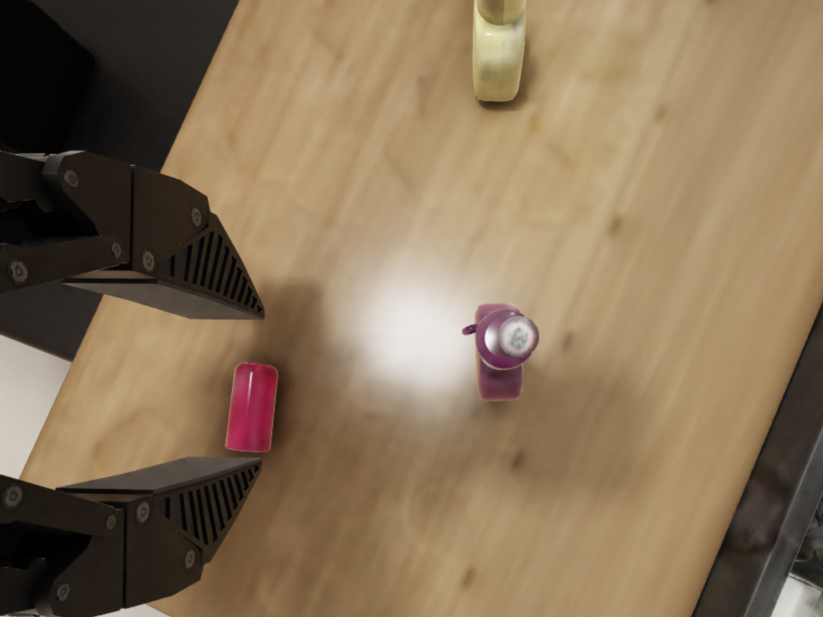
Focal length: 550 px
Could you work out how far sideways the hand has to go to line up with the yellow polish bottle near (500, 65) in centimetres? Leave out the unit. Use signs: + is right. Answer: +9.9
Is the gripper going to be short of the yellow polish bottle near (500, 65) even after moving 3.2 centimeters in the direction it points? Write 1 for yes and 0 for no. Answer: 0
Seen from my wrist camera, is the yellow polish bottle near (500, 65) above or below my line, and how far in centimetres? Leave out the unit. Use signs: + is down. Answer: -12.4
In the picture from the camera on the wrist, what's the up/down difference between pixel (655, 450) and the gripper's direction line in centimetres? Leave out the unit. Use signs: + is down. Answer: +2.7
